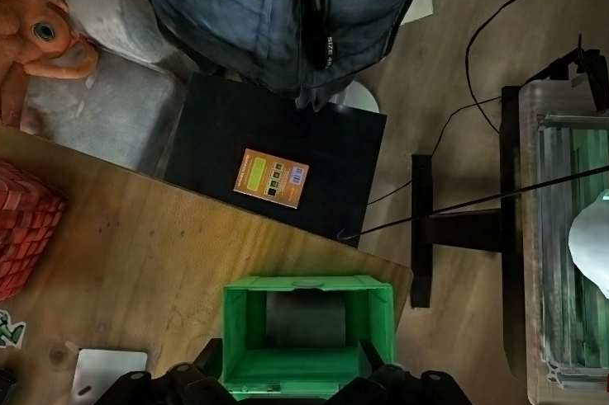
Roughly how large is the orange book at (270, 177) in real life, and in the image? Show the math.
Actual span ~ 19.4 cm
Edge pixels: (239, 169), (303, 187)
Span in the image = sqrt((303 - 239)**2 + (187 - 169)**2) = 66 px
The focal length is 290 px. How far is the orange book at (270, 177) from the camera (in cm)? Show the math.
Depth = focal length * actual span / span in the image = 290 * 19.4 / 66 = 85.2 cm
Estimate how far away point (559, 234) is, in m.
0.523
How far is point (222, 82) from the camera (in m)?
0.870
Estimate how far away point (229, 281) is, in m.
0.296
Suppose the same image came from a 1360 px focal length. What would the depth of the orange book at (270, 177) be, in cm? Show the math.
Depth = focal length * actual span / span in the image = 1360 * 19.4 / 66 = 399.8 cm
